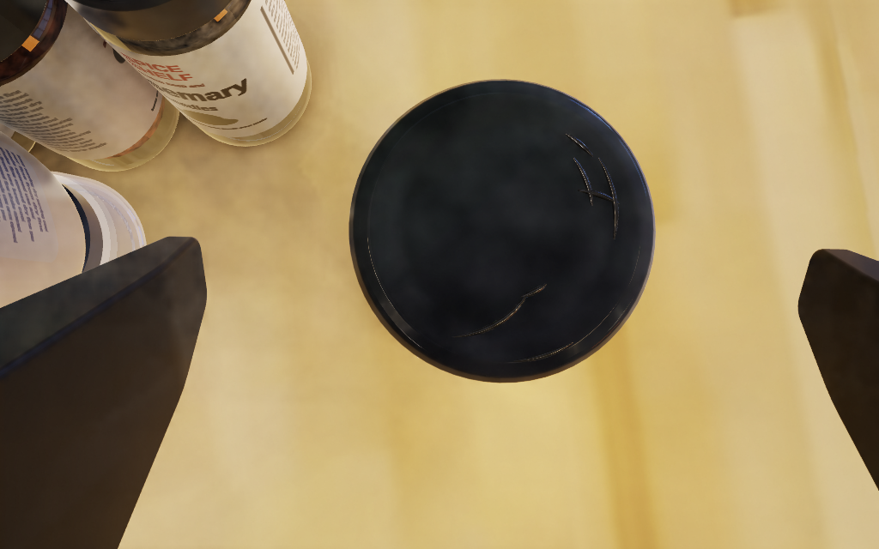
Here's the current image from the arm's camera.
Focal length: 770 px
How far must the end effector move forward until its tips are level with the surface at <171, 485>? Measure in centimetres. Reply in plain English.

The along-axis distance from the fingertips to the surface at <171, 485> works out to 9.4cm.

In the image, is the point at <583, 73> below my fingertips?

No.

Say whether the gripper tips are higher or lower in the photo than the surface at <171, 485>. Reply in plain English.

In the photo, the gripper tips appear higher than the surface at <171, 485>.

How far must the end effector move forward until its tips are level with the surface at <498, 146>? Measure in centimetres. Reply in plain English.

The along-axis distance from the fingertips to the surface at <498, 146> works out to 3.4cm.

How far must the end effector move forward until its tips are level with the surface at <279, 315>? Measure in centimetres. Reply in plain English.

The along-axis distance from the fingertips to the surface at <279, 315> works out to 12.6cm.

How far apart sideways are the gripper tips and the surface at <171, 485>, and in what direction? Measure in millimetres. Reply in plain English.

The sideways correction needed to align the end effector with the surface at <171, 485> is 98mm to the left.

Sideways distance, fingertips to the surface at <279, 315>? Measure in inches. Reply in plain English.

To line the gripper up with the surface at <279, 315>, it needs to move 2.5in to the left.

